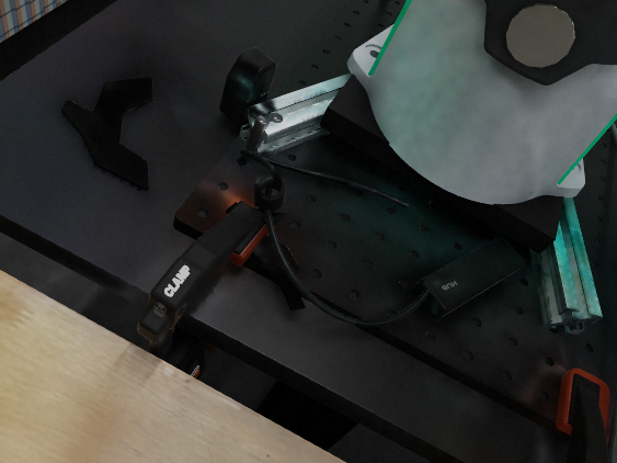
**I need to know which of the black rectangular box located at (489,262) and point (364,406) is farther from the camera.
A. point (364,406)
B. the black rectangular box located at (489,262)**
B. the black rectangular box located at (489,262)

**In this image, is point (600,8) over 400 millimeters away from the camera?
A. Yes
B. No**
B. No

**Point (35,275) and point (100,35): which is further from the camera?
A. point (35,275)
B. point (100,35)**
A. point (35,275)

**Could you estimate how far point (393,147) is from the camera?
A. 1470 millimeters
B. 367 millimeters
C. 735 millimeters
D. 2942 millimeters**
B. 367 millimeters

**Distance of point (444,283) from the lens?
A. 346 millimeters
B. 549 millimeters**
A. 346 millimeters

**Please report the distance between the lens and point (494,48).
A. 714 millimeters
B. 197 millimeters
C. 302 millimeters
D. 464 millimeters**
C. 302 millimeters

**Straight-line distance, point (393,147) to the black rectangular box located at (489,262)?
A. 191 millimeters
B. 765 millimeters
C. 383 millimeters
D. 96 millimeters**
D. 96 millimeters

